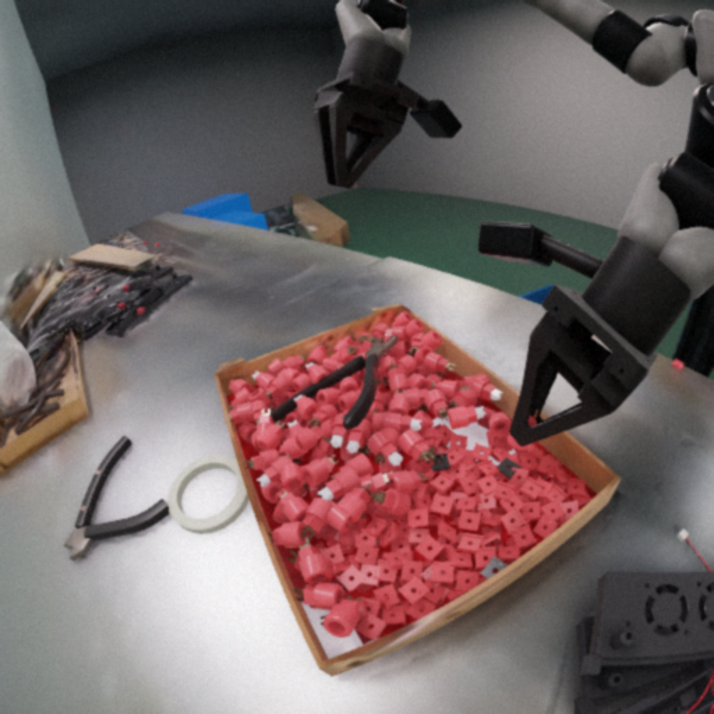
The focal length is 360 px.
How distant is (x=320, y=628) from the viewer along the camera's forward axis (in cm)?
17.9

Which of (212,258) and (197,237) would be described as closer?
(212,258)

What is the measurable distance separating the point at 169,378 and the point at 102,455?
0.142 metres

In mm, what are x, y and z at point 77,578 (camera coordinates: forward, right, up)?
(206, -249, -197)

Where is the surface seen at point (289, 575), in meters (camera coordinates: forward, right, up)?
(0.212, -0.046, -0.150)

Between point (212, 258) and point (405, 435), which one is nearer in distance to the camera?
point (405, 435)

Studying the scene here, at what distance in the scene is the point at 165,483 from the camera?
294mm

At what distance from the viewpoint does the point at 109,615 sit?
0.182 meters

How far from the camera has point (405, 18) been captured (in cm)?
24.3

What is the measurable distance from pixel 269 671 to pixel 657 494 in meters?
0.310

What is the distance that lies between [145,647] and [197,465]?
173 millimetres

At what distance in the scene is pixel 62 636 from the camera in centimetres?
15.7

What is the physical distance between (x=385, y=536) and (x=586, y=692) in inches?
6.72

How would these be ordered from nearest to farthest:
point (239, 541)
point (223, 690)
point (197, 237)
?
point (223, 690) → point (239, 541) → point (197, 237)

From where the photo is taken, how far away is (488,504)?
0.744 feet

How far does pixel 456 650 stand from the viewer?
0.516ft

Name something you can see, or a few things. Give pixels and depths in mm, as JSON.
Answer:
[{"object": "black handled cutting pliers", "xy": [371, 360], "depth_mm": 323}, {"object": "red connector", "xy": [354, 434], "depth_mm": 280}]

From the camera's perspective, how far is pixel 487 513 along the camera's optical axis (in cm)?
22.3
